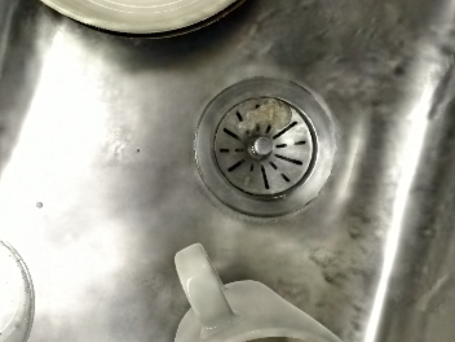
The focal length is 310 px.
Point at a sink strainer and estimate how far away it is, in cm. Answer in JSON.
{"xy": [255, 162], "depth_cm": 27.8}
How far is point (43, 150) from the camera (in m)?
0.257
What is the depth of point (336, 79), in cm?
25.8
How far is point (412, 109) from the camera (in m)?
0.244
